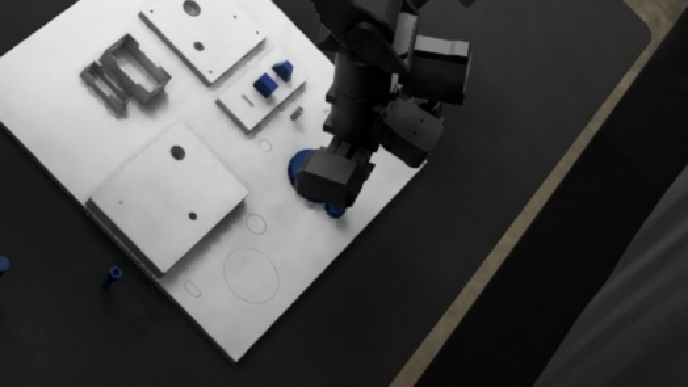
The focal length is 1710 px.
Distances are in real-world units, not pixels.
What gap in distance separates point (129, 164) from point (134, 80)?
100 millimetres

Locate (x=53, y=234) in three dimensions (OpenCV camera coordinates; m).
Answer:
(-0.283, 0.040, 1.665)

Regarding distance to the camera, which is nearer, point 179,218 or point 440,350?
point 179,218

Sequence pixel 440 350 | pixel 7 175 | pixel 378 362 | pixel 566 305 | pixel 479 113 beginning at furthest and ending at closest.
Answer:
pixel 566 305
pixel 440 350
pixel 479 113
pixel 378 362
pixel 7 175

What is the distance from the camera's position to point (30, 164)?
1.689 metres

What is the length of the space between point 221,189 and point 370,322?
213 mm

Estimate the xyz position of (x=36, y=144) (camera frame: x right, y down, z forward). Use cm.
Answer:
(-30.5, -4.8, 169.5)

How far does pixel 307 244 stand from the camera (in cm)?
180.7

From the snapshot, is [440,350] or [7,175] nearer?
[7,175]

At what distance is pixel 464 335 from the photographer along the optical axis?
117.98 inches

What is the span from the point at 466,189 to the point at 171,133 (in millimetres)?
382

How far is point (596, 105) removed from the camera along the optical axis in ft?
7.047

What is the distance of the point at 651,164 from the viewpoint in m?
3.451

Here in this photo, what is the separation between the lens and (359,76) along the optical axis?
1.640 meters

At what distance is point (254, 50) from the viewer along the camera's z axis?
1.896 meters

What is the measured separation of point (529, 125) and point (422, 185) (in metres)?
0.205

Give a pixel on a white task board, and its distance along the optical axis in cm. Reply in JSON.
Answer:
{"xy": [117, 67], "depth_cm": 177.2}

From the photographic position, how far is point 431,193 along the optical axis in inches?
76.30
